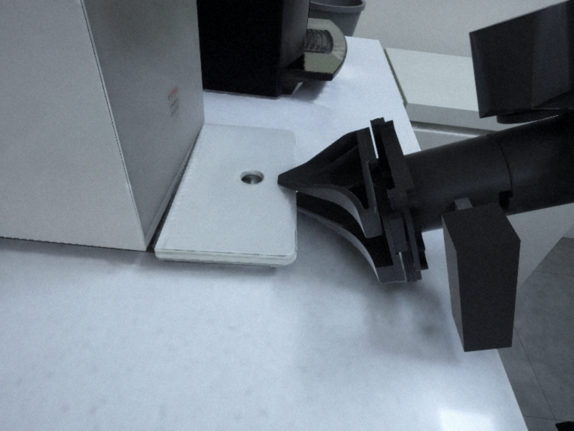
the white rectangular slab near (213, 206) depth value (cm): 28
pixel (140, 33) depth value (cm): 20
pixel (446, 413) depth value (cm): 20
